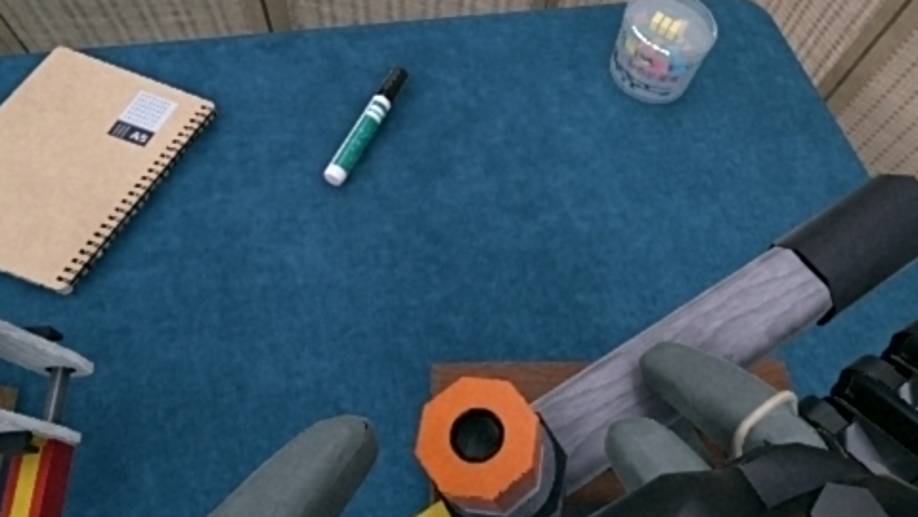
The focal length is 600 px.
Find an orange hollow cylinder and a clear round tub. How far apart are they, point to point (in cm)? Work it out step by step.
Orange hollow cylinder: at (519, 443), depth ~ 11.1 cm
Clear round tub: at (662, 60), depth ~ 60.5 cm
Difference across the image ~ 28.8 cm
Depth difference = 60.5 - 11.1 = 49.4 cm
Distance = sqrt(difference across the image**2 + depth difference**2) = sqrt(28.8**2 + 49.4**2) = 57.2 cm
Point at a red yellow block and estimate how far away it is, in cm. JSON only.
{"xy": [35, 512], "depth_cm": 27.4}
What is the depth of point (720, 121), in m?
0.672
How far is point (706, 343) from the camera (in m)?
0.168
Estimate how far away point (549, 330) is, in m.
0.530
